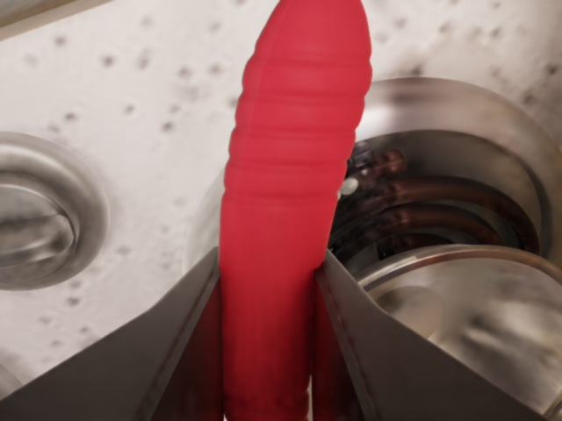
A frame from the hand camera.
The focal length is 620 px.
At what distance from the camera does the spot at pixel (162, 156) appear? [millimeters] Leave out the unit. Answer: 179
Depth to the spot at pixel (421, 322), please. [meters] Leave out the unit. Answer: 0.210
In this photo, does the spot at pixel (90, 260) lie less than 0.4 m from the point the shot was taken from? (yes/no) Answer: yes
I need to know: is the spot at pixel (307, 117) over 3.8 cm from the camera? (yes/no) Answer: yes
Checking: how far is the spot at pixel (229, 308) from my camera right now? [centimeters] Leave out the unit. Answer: 9.1
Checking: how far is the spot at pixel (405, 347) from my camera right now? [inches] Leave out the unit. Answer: 2.6
